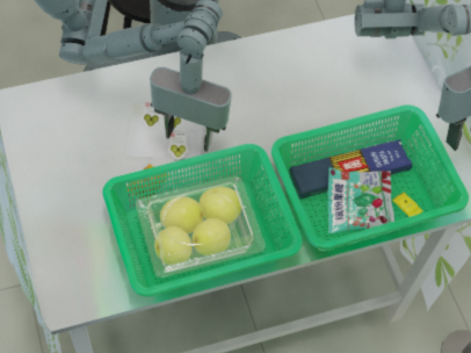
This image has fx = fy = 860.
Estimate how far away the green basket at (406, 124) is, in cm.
186.8
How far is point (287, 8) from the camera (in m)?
3.08
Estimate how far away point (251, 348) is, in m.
2.46
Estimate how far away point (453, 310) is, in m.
2.55
